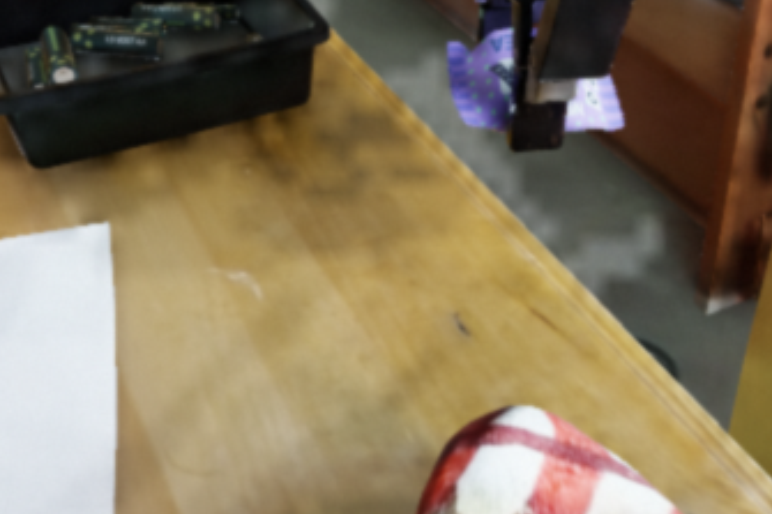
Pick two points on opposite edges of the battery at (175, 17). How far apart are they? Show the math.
True size ≈ 5.1 cm
Endpoints: (131, 17), (218, 17)
Apparent size = 218 - 131 = 87 px
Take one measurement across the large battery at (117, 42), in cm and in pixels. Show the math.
True size ≈ 5.2 cm
Endpoints: (71, 39), (163, 46)
Apparent size = √((163 - 71)² + (46 - 39)²) = 92 px
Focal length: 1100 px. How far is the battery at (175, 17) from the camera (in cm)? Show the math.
Depth = focal length × true size / apparent size = 1100 × 5.1 / 87 = 64.5 cm
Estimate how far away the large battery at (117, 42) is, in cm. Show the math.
Depth = focal length × true size / apparent size = 1100 × 5.2 / 92 = 62.2 cm
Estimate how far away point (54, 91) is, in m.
0.51
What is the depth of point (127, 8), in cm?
66.8
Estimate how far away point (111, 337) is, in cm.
43.7
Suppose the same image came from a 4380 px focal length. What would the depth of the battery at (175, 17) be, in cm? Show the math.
Depth = focal length × true size / apparent size = 4380 × 5.1 / 87 = 256.8 cm
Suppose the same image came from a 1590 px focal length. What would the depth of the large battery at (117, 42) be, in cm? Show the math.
Depth = focal length × true size / apparent size = 1590 × 5.2 / 92 = 89.9 cm
